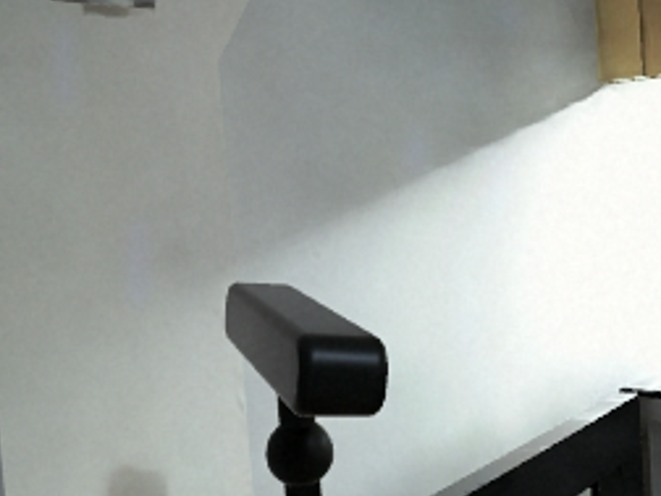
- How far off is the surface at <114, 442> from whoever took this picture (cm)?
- Approximately 62.5 cm.
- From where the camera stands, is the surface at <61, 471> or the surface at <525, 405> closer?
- The surface at <61, 471> is in front.
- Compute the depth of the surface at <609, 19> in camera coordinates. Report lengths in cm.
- Depth: 101.7 cm.
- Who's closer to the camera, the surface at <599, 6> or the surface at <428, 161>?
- Looks like the surface at <428, 161>.
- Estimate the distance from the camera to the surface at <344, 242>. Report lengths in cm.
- About 76.7 cm from the camera.
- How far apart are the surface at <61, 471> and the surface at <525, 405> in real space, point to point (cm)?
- They're about 47.6 cm apart.
